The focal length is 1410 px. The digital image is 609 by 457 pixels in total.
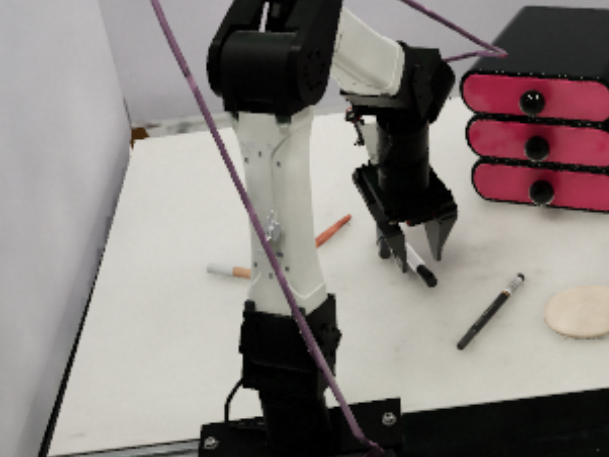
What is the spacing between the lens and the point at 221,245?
1773 mm

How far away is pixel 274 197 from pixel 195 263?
0.496 metres

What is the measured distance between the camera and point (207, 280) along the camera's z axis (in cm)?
170.9

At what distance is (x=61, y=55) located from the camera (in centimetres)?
179.4

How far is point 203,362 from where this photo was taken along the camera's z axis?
156.3 cm

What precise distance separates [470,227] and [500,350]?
0.257m

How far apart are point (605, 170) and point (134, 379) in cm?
59.5

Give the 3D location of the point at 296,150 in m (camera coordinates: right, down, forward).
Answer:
(-0.007, -0.070, 1.261)

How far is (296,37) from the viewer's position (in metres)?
1.218

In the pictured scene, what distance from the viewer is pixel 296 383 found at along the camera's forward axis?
1335 mm

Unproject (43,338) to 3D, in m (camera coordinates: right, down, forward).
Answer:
(-0.290, 0.123, 1.594)

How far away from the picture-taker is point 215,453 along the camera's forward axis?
1381 mm

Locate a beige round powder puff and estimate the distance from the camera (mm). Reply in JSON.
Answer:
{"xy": [595, 304], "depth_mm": 1509}

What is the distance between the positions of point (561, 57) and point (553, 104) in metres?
0.061

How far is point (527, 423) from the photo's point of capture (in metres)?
1.377
